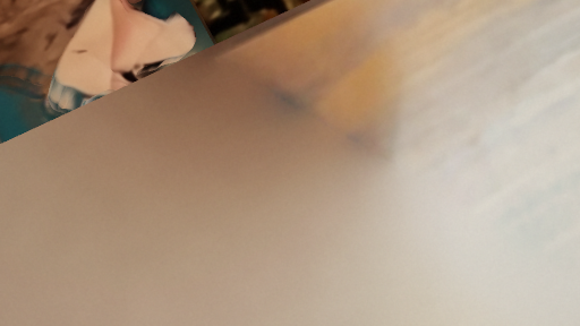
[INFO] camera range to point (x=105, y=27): 38.7 in
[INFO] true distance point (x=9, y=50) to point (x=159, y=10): 3.3 in
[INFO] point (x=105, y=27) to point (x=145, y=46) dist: 0.9 in
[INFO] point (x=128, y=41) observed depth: 38.6 in
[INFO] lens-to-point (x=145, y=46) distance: 38.6 in
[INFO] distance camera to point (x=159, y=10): 39.6 in
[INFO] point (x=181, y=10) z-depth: 39.6 in
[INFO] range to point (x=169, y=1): 39.7 in
